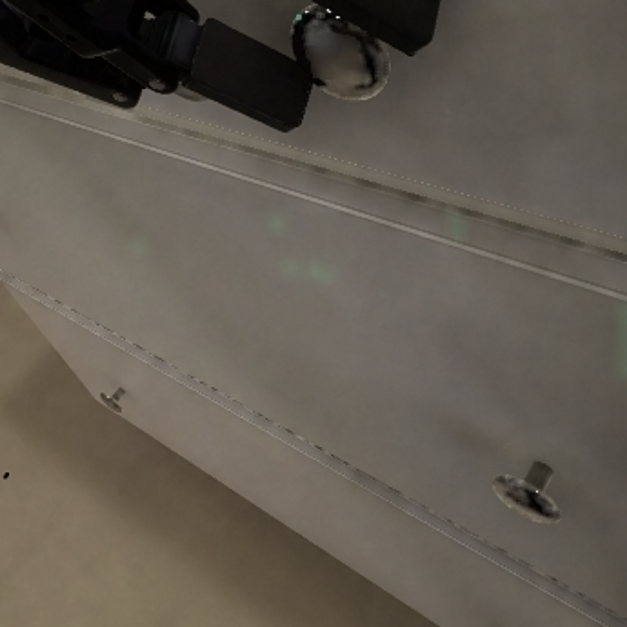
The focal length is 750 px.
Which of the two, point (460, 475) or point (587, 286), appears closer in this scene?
point (587, 286)

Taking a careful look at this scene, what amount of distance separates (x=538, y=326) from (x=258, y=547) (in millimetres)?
750

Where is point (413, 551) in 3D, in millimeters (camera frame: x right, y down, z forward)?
(74, 179, 607)

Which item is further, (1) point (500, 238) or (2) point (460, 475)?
(2) point (460, 475)

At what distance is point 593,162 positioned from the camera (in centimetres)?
20.7

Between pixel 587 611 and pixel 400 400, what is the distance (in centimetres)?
19.0

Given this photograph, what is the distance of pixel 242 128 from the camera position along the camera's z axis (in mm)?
290

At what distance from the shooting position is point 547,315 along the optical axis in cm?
27.0

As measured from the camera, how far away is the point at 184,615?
3.042ft

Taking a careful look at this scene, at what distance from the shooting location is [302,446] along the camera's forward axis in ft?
1.910

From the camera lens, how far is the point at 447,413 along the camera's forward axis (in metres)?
0.380

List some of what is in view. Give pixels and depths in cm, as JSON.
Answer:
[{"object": "counter drawer", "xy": [208, 244], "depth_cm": 39.1}]

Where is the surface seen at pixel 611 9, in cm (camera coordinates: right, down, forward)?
(6.6, -6.8, 16.9)

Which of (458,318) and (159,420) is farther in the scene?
(159,420)

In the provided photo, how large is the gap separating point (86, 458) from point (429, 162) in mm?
954

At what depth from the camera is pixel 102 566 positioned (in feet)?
3.231

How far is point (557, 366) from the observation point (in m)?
0.292

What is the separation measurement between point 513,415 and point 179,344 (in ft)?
0.964
